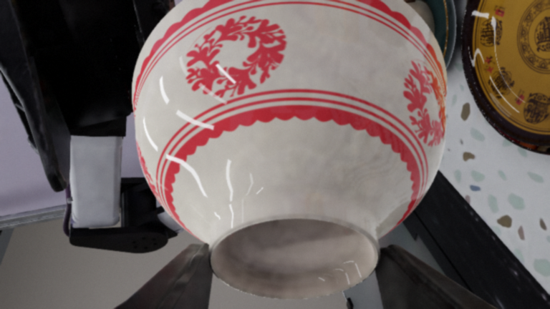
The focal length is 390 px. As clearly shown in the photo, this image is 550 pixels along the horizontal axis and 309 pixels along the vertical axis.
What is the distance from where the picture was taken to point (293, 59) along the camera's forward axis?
0.094m

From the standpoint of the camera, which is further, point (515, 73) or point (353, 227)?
point (515, 73)

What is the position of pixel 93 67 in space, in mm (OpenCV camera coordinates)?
(-110, -53, 235)

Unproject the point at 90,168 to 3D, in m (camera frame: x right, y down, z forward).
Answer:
(-0.199, 0.015, 0.418)

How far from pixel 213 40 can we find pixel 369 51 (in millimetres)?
40

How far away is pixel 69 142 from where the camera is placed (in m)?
0.221

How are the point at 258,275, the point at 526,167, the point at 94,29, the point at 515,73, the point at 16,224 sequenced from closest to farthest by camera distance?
the point at 258,275 < the point at 94,29 < the point at 515,73 < the point at 526,167 < the point at 16,224

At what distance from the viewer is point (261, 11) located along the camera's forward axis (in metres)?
0.100

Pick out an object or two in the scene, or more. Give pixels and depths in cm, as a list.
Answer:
- white bowl (276, 121): 9.5 cm

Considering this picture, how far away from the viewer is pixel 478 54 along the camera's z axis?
34.0cm

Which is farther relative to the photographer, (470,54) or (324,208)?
(470,54)

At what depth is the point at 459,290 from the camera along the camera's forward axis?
78 mm

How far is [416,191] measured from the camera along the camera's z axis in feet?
0.385

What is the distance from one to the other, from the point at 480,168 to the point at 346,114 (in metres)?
0.354

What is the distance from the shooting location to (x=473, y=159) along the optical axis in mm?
401

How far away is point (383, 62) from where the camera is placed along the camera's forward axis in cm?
9.9

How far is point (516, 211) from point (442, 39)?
18.3 cm
